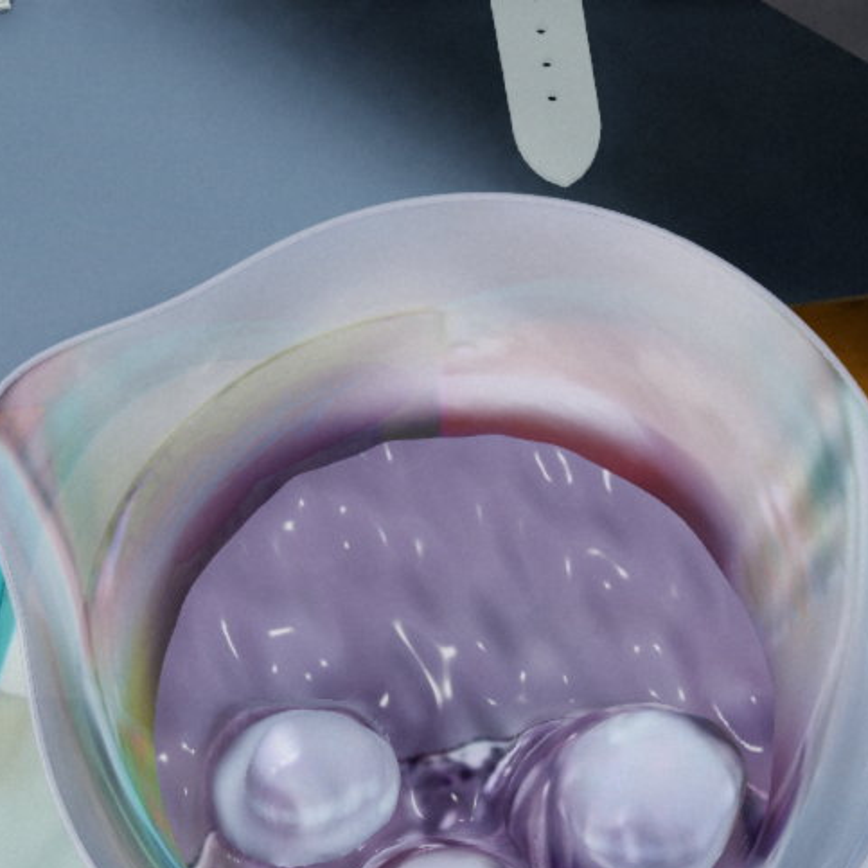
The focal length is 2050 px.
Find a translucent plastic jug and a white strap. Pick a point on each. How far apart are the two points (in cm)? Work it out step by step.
Translucent plastic jug: pixel (354, 540), depth: about 31.5 cm
White strap: pixel (545, 130), depth: about 37.1 cm
Offset across the image: about 8.6 cm
Depth offset = 37.1 - 31.5 = 5.6 cm
Total distance = sqrt(offset across the image^2 + depth offset^2) = sqrt(8.6^2 + 5.6^2) = 10.3 cm
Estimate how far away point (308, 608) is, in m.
0.310
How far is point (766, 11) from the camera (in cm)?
38.0
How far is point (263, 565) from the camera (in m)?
0.314
